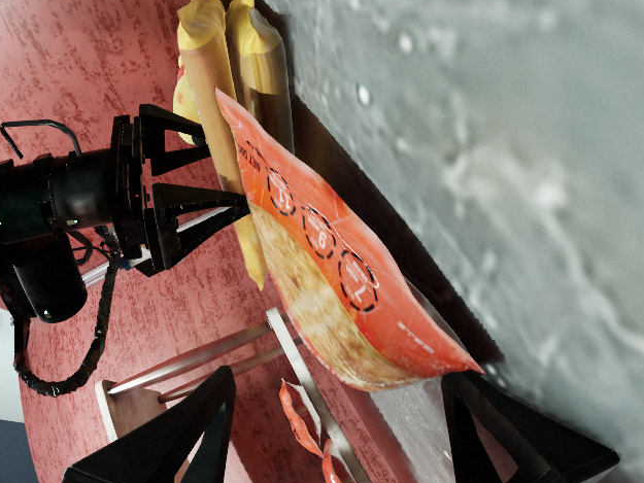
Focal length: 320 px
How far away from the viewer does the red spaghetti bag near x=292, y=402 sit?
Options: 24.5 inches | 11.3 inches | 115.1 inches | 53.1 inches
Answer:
11.3 inches
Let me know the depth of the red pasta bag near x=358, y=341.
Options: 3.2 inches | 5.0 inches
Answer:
5.0 inches
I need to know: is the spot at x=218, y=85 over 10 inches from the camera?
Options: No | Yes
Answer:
No
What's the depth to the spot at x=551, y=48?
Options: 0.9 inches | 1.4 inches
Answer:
1.4 inches
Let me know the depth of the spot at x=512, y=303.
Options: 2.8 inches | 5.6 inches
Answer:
2.8 inches
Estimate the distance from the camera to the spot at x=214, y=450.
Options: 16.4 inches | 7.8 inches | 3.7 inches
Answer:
3.7 inches
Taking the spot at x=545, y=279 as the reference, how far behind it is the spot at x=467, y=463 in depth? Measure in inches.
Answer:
1.2 inches.
